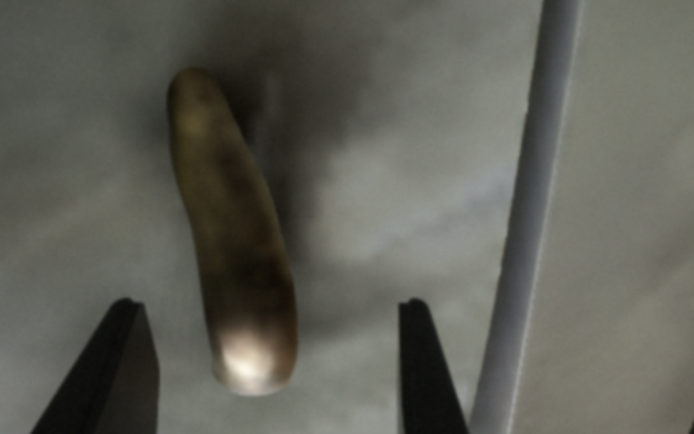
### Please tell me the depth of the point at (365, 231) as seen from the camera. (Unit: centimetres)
10.0 centimetres

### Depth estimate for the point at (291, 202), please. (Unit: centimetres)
9.3 centimetres

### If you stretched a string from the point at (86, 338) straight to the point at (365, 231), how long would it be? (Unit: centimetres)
3.6 centimetres

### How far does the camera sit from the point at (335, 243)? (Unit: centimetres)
9.9 centimetres

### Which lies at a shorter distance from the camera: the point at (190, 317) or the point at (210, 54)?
The point at (210, 54)

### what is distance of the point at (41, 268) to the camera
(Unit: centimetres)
8.8 centimetres

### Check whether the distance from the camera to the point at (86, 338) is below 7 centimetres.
No

